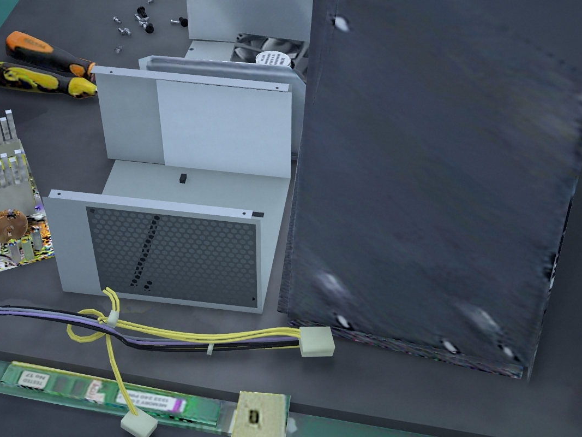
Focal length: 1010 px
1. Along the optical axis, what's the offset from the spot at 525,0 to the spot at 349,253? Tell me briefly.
It's 0.144 metres deeper.
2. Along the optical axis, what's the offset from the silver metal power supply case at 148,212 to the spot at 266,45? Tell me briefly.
It's 0.238 metres deeper.
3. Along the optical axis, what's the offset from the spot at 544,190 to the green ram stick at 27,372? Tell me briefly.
It's 0.114 metres deeper.
